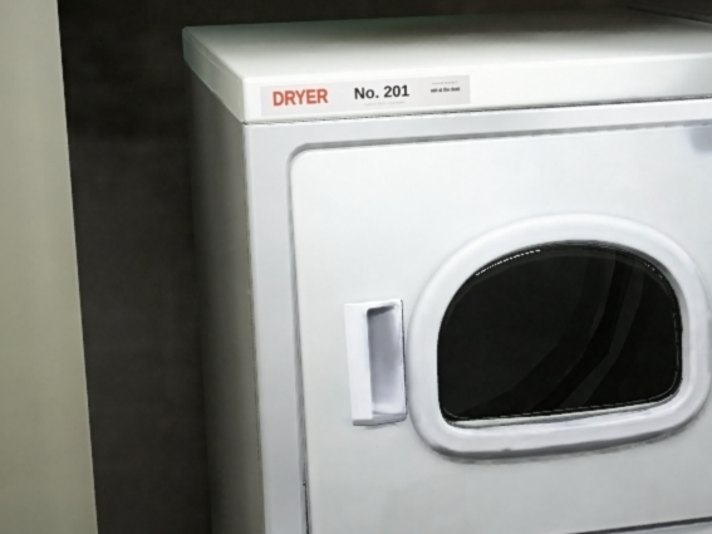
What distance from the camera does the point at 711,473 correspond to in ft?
5.824

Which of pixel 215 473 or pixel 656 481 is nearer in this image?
pixel 656 481

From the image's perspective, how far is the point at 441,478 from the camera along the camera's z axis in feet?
5.627

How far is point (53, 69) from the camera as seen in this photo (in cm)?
153.3

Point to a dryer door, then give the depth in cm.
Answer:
[539,261], 168.3 cm

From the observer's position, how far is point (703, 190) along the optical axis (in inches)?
66.75

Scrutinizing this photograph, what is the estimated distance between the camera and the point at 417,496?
1715 mm

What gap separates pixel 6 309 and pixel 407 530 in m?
0.498

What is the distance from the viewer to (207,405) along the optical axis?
234.2cm

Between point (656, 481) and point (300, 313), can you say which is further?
point (656, 481)

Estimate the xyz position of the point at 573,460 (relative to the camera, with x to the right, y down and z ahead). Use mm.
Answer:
(245, 218, 1739)

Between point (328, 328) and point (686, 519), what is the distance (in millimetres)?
489

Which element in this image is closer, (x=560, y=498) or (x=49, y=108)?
(x=49, y=108)

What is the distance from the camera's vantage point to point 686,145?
5.512 ft

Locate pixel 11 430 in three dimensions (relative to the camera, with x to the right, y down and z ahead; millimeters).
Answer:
(-351, 167, 1611)

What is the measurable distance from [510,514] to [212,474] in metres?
0.725

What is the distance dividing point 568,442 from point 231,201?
0.465m

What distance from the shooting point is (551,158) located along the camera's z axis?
165.5cm
